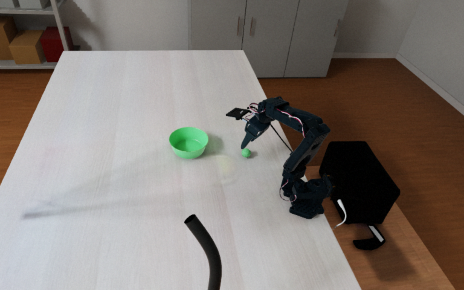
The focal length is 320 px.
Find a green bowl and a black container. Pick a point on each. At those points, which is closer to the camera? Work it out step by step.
Green bowl: at (191, 142), depth ≈ 98.0 cm
Black container: at (351, 168), depth ≈ 163.7 cm
Depths: 98.0 < 163.7
Answer: green bowl
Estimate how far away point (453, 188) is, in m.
1.961
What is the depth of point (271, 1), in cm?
234.0
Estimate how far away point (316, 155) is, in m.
2.097
